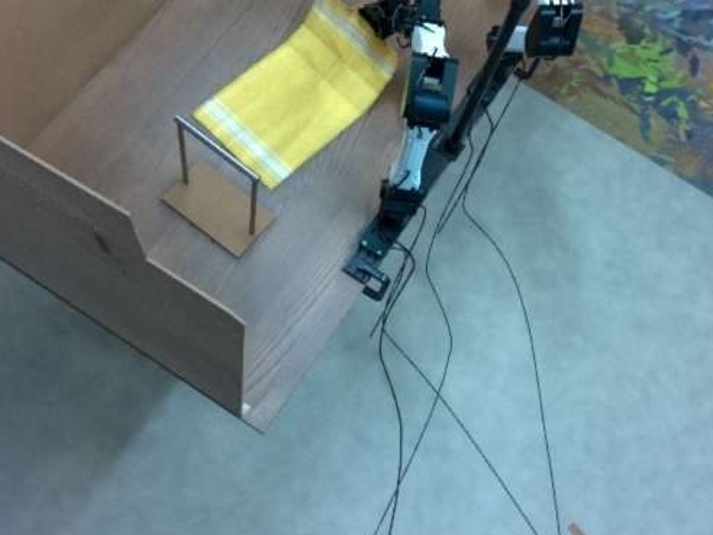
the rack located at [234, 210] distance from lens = 2.01 m
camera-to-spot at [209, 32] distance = 2.18 m
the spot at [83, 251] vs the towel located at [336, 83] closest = The spot at [83, 251]
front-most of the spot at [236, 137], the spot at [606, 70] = The spot at [236, 137]
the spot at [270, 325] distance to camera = 1.94 m
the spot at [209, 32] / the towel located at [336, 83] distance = 0.34 m
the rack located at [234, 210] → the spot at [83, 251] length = 0.62 m
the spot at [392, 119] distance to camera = 2.16 m
